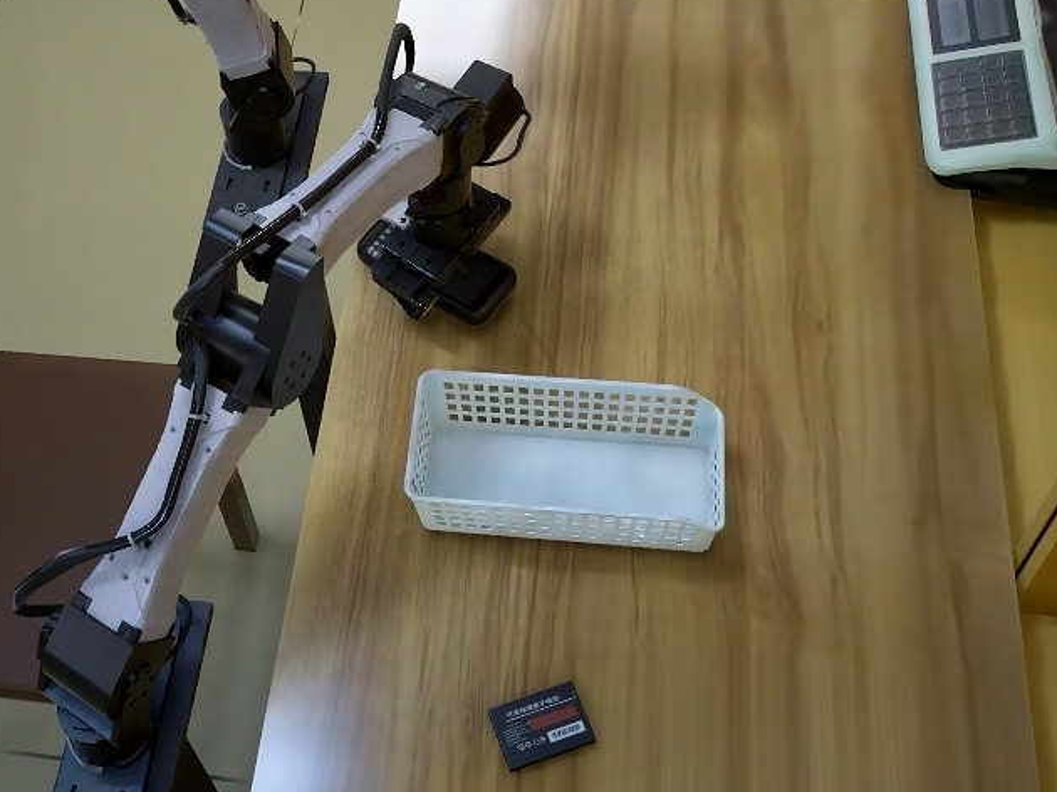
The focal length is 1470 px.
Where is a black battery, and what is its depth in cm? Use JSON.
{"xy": [547, 725], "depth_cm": 115.3}
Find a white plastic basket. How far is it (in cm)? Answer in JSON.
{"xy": [678, 475], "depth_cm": 127.9}
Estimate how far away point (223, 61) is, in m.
1.402
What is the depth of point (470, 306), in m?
1.373
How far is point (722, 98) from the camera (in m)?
1.537
